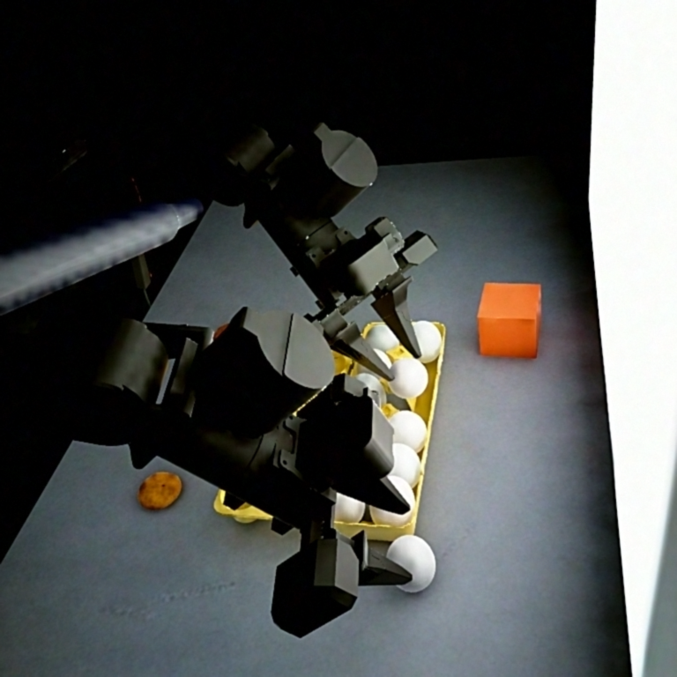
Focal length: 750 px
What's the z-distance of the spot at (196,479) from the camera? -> The camera is 77.4 cm from the spot at (196,479).
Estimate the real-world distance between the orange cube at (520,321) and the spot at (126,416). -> 47.4 cm
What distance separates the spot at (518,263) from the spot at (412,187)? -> It's about 25.8 cm.
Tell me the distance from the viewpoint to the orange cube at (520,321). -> Somewhere near 78.5 cm.
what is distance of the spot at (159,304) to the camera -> About 102.4 cm from the camera.
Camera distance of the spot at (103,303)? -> 187.0 cm or so.
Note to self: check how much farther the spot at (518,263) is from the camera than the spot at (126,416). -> The spot at (518,263) sits 51.1 cm further back.
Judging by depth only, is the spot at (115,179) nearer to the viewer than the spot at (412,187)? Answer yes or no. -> no
